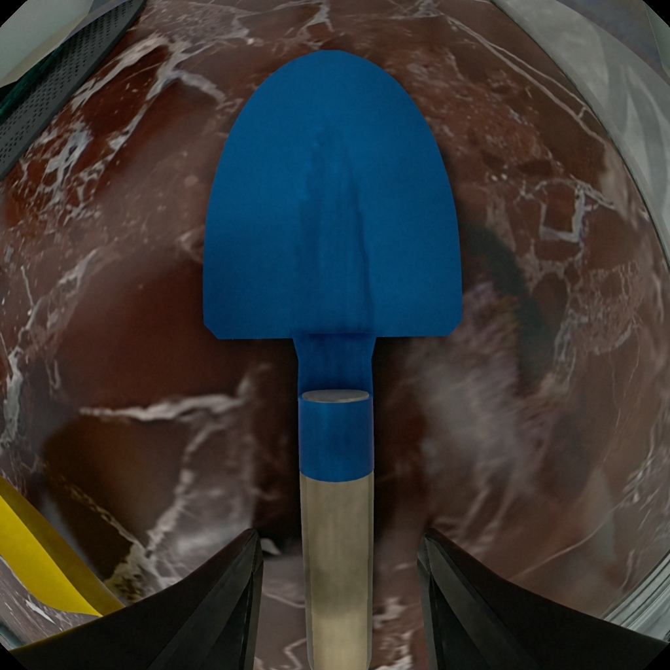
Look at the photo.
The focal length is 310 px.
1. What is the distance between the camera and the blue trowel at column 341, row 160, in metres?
Roughly 0.073 m from the viewpoint.
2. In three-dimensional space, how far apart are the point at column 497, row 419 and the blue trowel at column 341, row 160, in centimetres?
Approximately 8.2 cm.
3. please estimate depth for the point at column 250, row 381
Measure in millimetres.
Depth: 77 mm.
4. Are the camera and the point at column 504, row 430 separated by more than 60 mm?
yep
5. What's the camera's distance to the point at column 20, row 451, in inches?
Its depth is about 3.0 in.
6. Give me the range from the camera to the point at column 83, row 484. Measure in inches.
Maybe 3.0 in.
